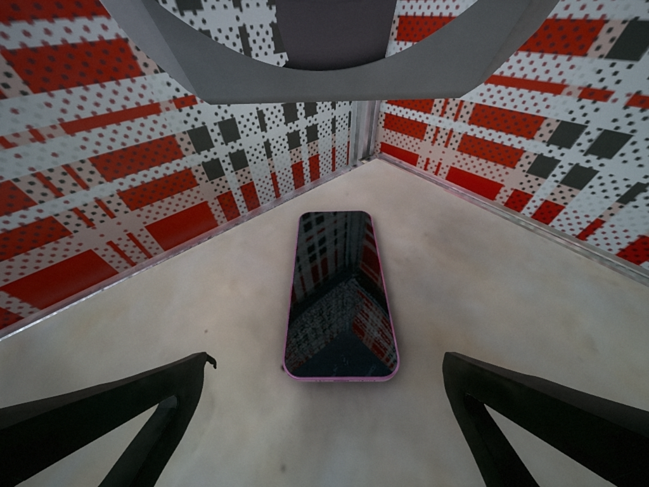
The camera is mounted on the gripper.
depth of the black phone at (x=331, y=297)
About 166 mm.
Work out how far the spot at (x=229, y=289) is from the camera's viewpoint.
About 184 mm.
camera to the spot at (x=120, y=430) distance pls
About 125 mm.
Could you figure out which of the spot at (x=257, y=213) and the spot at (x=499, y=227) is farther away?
The spot at (x=257, y=213).
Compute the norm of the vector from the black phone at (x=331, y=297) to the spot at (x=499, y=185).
About 266 mm.
